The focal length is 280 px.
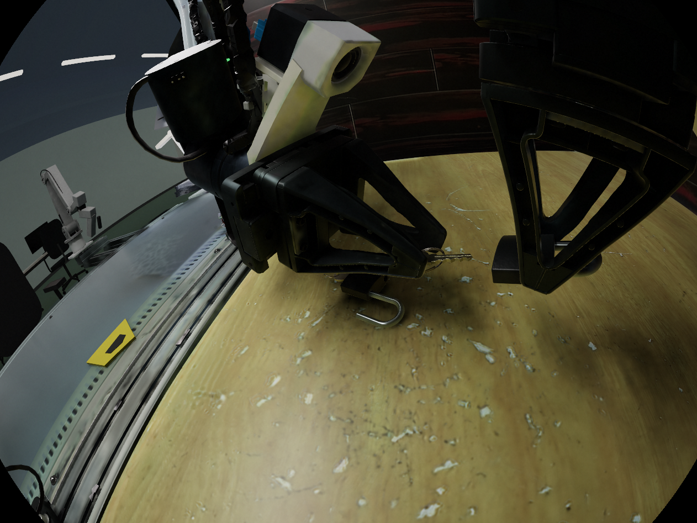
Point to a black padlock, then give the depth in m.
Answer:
[358, 281], 0.226 m

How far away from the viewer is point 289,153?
0.477 feet

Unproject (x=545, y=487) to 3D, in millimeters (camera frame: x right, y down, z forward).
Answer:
(93, 106, 74)

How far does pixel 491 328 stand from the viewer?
168 millimetres

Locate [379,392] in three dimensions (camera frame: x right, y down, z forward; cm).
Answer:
(1.8, 7.7, 14.9)

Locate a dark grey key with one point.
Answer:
(432, 260)

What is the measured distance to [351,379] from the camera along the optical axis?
161mm

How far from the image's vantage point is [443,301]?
0.20 m

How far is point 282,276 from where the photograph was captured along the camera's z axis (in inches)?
11.03

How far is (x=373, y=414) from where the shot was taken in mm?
137

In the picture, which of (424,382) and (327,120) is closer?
(424,382)

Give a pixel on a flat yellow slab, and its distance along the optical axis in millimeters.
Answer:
(117, 335), 228 millimeters

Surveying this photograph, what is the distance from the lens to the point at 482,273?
219 mm

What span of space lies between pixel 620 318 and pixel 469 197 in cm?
26.1

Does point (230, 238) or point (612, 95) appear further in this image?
point (230, 238)

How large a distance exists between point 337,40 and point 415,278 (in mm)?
114

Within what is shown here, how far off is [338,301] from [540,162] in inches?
20.55

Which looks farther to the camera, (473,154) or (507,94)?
(473,154)

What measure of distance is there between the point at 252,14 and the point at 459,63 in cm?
54.4

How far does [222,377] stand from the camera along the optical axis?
178mm
